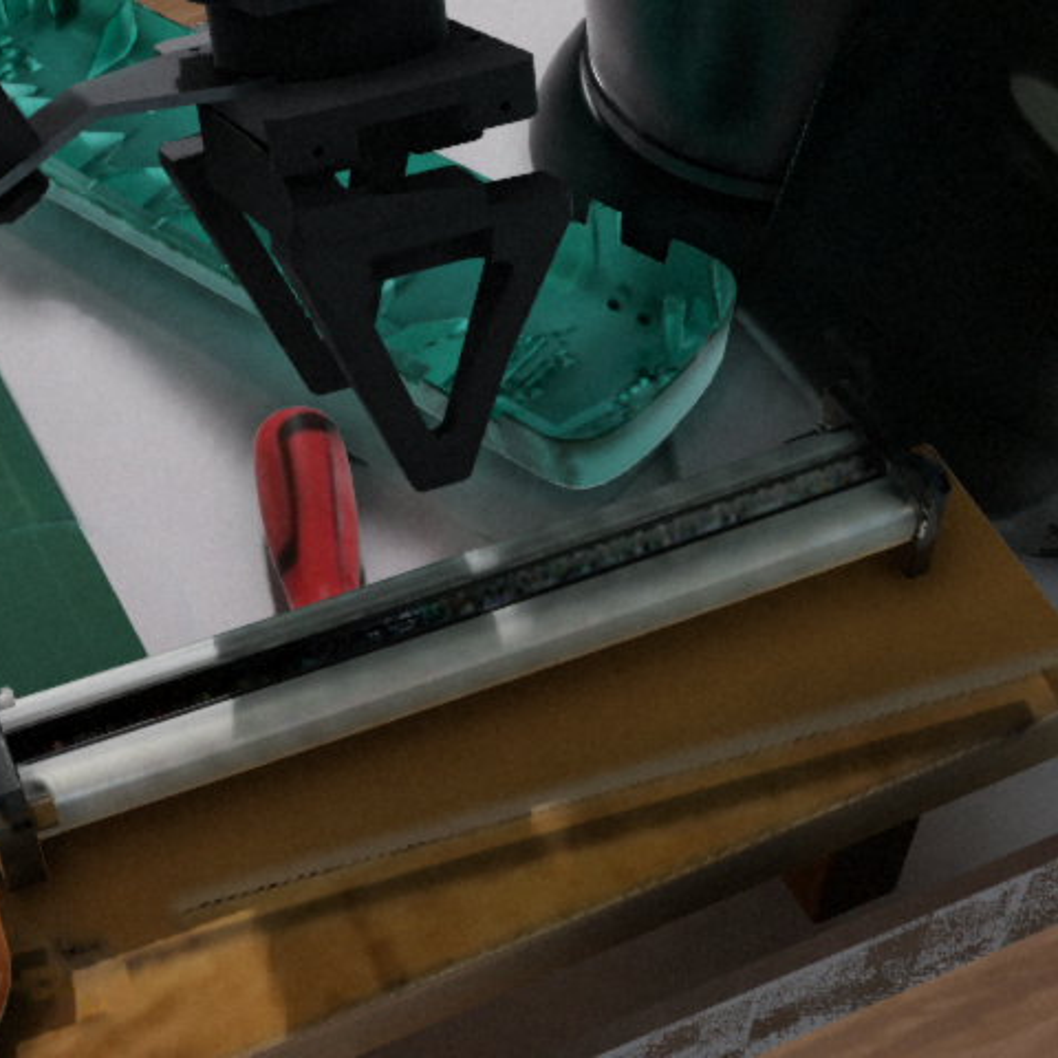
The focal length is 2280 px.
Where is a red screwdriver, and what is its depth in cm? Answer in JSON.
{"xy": [289, 470], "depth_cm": 72.8}
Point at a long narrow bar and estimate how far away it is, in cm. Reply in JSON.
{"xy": [243, 688], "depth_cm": 60.8}
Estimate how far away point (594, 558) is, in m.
0.62
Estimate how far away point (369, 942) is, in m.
0.58
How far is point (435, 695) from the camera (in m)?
0.60
